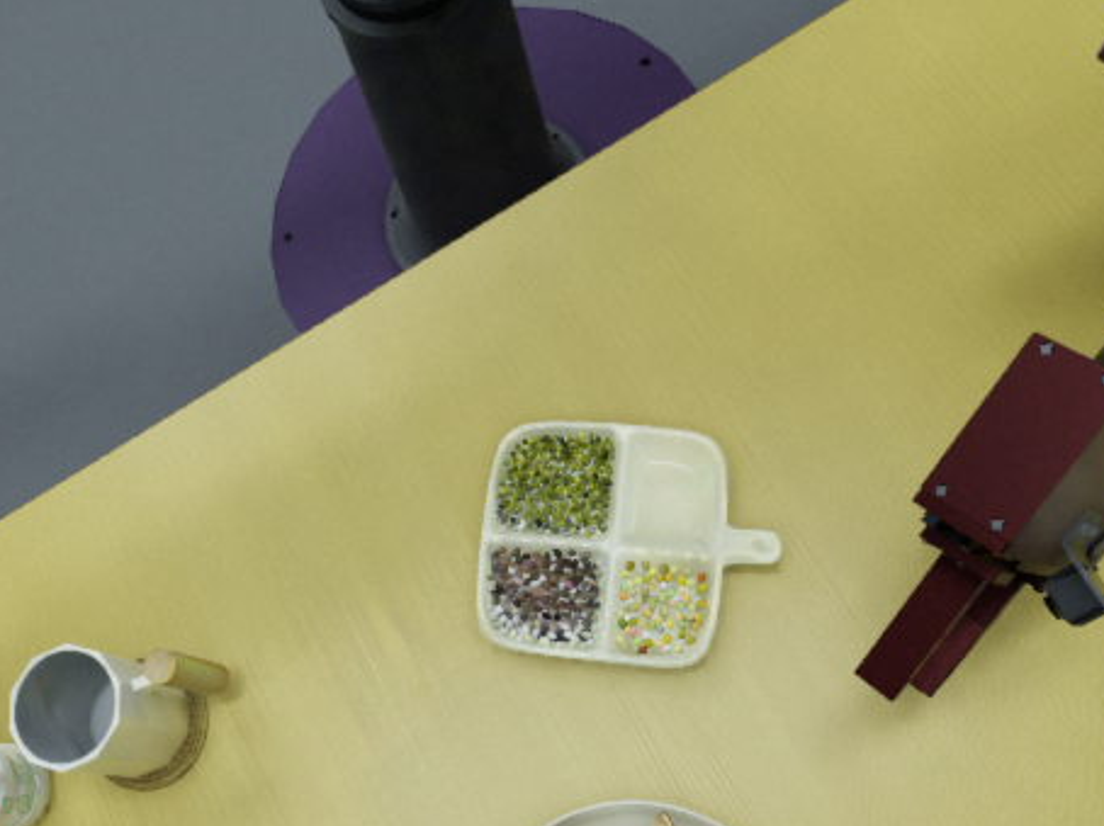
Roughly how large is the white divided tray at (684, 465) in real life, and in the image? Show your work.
True size ≈ 19.7 cm
Edges: (481, 527), (777, 560)
Apparent size = sqrt((777 - 481)^2 + (560 - 527)^2) = 298 px
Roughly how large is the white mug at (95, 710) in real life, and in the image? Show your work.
True size ≈ 12.3 cm
Edges: (10, 706), (186, 715)
Apparent size = sqrt((186 - 10)^2 + (715 - 706)^2) = 176 px
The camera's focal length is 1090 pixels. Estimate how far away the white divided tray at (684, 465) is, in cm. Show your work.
Depth = focal length * true size / apparent size = 1090 * 19.7 / 298 = 72.1 cm
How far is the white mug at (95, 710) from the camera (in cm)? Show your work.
Depth = focal length * true size / apparent size = 1090 * 12.3 / 176 = 76.2 cm
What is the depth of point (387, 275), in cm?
133.6
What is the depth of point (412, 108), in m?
1.010
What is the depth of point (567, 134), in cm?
130.7
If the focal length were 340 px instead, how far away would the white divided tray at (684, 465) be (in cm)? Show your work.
Depth = focal length * true size / apparent size = 340 * 19.7 / 298 = 22.5 cm
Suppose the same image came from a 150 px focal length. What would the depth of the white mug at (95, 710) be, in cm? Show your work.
Depth = focal length * true size / apparent size = 150 * 12.3 / 176 = 10.5 cm
